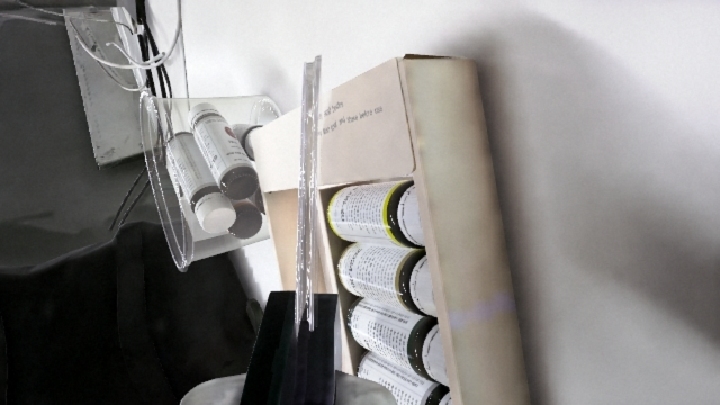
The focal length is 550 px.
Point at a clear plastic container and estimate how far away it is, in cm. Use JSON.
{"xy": [213, 168], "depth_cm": 31.4}
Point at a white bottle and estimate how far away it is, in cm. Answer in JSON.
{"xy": [359, 204], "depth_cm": 20.5}
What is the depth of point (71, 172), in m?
1.01
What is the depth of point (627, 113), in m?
0.12
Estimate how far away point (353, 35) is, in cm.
23.7
